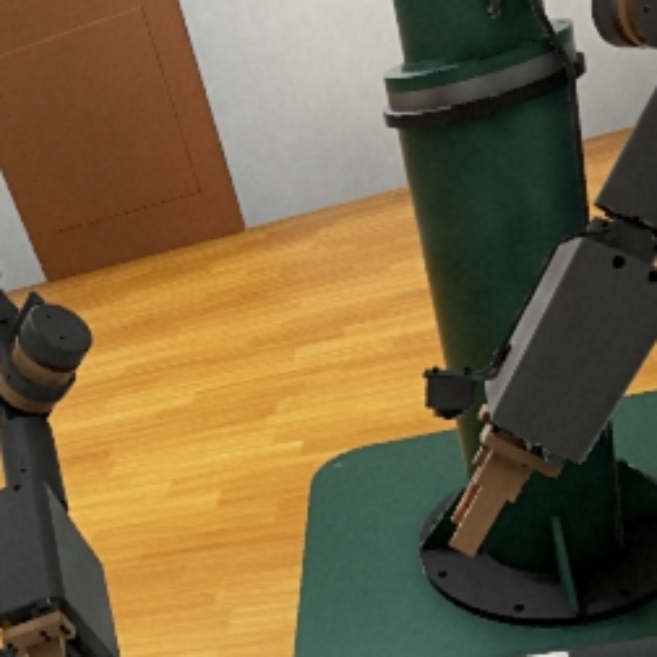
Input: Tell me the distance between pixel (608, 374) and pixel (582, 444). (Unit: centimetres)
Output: Straight-line distance, pixel (608, 374) to pixel (582, 444): 3.2 cm.
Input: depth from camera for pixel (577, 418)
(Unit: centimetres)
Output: From the lens, pixel (577, 418) is about 38.3 cm away.
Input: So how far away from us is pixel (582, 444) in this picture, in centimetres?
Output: In this image, the depth of pixel (582, 444) is roughly 38.5 cm.
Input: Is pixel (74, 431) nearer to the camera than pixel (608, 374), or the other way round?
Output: In the depth comparison of pixel (608, 374) and pixel (74, 431), the closer one is pixel (608, 374).
